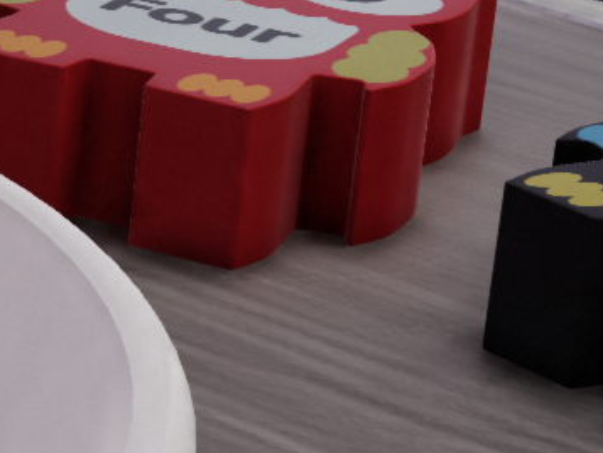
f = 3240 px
**Camera distance of point (26,201)? Give it in centimetres.**
18.2 cm

**Could you estimate how far the red owl toy near (135,97) is from the camera? Give it in centimetres.**
34.9 cm

**quick q: point (445,354) farther from cam than point (19,271)? (yes/no)**
yes

